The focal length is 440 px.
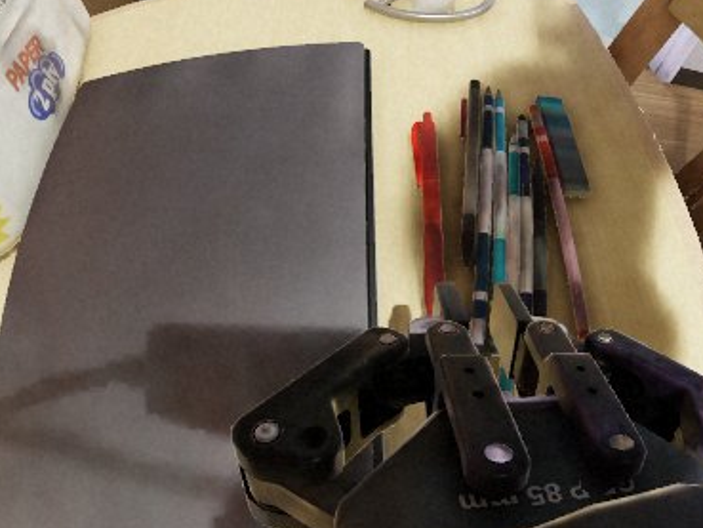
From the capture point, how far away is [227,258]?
0.216 meters

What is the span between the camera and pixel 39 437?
181 mm

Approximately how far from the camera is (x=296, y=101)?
0.259 meters

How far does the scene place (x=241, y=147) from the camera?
0.805 ft

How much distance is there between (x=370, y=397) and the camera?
5.05 inches

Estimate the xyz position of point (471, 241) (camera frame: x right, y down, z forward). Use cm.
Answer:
(6.3, -1.3, 22.6)

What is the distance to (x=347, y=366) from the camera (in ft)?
0.346

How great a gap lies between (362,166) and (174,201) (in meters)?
0.107

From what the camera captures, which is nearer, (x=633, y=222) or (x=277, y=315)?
(x=277, y=315)

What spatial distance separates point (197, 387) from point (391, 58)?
0.257 meters

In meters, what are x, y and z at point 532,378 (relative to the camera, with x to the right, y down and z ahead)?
(0.055, 0.035, 0.123)

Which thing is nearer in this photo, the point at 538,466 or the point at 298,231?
the point at 538,466

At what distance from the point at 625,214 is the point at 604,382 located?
0.201 m

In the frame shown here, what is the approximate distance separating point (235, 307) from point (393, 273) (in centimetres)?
8.3

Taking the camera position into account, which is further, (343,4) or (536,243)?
(343,4)

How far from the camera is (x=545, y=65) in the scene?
0.297m

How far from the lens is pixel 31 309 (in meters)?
0.211

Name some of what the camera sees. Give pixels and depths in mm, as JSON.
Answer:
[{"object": "light blue white pencil", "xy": [502, 172], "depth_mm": 245}, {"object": "silver metal holder", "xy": [446, 18], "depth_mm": 312}, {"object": "red pen", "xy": [429, 151], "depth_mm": 249}, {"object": "navy white pencil", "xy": [528, 244], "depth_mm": 224}]
